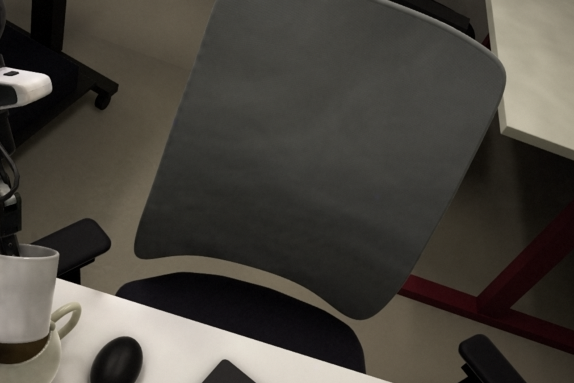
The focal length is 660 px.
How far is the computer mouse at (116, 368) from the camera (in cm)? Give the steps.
Actual size ≈ 6.1 cm
Endpoints: (94, 357), (137, 378)
Apparent size = √((137 - 94)² + (378 - 357)²) = 48 px
Depth = focal length · actual size / apparent size = 660 · 6.1 / 48 = 83.9 cm
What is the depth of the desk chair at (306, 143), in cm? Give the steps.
Actual size ≈ 44.5 cm
Endpoints: (180, 101), (455, 194)
Apparent size = √((455 - 180)² + (194 - 101)²) = 290 px
Depth = focal length · actual size / apparent size = 660 · 44.5 / 290 = 101.3 cm
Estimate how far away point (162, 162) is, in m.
1.029
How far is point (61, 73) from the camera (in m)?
2.000
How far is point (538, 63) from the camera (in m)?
1.713
